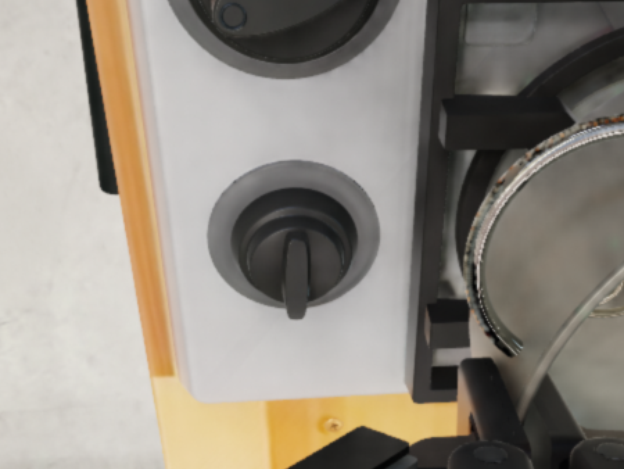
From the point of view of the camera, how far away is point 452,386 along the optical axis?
272mm

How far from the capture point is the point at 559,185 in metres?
0.152

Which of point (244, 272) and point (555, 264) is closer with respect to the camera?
point (555, 264)

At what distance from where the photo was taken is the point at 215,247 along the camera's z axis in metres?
0.250

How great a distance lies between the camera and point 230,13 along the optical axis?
0.192 meters

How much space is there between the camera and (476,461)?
116 millimetres

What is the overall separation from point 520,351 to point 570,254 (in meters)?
0.019

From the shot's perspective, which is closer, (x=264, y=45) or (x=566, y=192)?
(x=566, y=192)

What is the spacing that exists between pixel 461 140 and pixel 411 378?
0.090m

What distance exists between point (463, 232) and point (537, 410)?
0.357 ft

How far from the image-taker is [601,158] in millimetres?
147

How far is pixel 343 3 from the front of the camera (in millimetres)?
202

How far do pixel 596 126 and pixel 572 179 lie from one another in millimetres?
28

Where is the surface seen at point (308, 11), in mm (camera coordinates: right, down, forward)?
(-1, -50, 195)

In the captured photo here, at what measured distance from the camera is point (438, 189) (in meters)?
0.232

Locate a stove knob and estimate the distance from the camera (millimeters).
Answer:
(309, 253), 234 millimeters

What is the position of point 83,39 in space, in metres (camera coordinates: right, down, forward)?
(-0.076, -0.065, 0.294)
